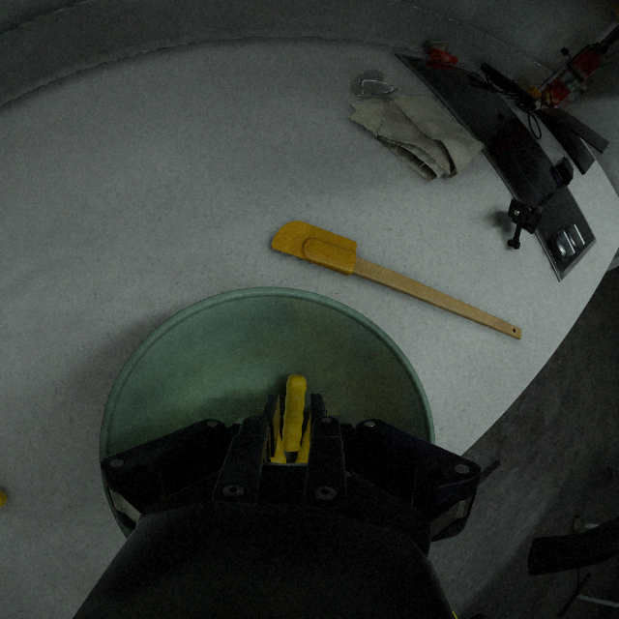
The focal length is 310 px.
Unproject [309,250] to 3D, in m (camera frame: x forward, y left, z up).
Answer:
(0.250, 0.000, 0.048)

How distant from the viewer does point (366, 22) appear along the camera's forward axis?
38.9cm

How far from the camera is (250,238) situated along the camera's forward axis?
24.9 cm

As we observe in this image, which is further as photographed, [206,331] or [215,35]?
[215,35]

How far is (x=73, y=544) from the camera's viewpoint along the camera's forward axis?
14.0cm

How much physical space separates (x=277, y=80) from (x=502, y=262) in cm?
36.3

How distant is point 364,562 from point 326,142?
0.348 metres

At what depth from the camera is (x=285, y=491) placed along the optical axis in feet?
0.272

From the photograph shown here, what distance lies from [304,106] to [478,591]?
6.892 ft

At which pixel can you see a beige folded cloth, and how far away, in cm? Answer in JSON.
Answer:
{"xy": [394, 126], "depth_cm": 33.8}

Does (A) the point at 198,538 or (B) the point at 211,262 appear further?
(B) the point at 211,262

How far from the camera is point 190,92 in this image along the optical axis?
0.280m

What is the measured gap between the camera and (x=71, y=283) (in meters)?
0.196

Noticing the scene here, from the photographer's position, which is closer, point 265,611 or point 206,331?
point 265,611

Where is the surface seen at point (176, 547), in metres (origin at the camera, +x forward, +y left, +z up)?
(0.034, 0.020, -0.035)

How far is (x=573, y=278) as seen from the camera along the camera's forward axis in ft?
1.291

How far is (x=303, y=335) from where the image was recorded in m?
0.183

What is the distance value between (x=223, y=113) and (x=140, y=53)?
199 mm

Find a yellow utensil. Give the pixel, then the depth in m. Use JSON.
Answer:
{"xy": [320, 247], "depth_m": 0.254}
